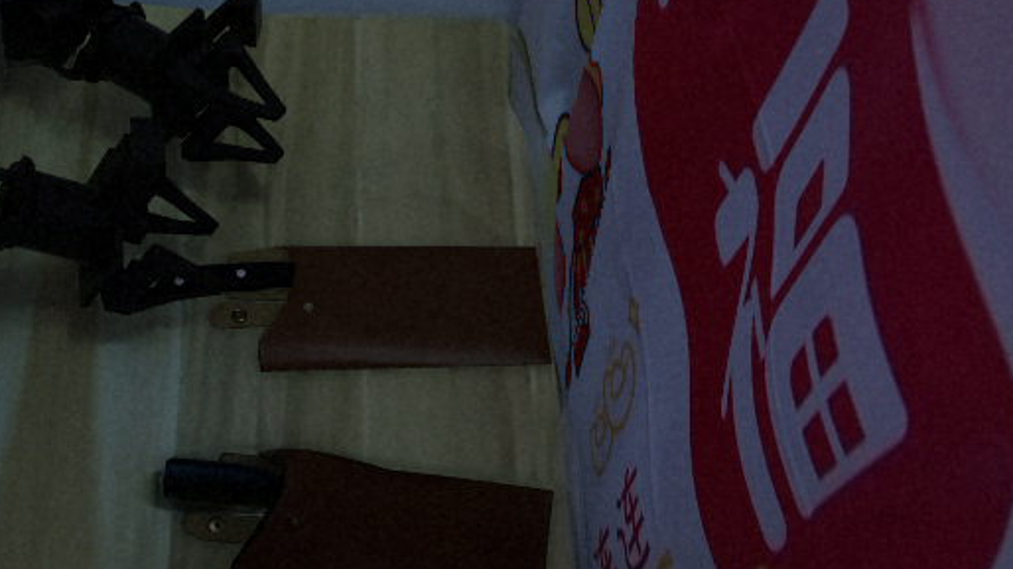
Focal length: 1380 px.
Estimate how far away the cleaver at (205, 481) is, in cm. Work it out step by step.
True size ≈ 8.2 cm
Edges: (162, 478), (277, 487)
Size in the image = √((277 - 162)² + (487 - 478)²) = 115 px
Distance = focal length · true size / size in the image = 1380 · 8.2 / 115 = 98.4 cm
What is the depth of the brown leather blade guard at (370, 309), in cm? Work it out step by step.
True size ≈ 26.7 cm
Edges: (211, 309), (543, 309)
Size in the image = 543 - 211 = 332 px
Distance = focal length · true size / size in the image = 1380 · 26.7 / 332 = 111.0 cm
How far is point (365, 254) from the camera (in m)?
1.126
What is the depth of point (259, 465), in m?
1.024
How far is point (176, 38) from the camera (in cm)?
105.5
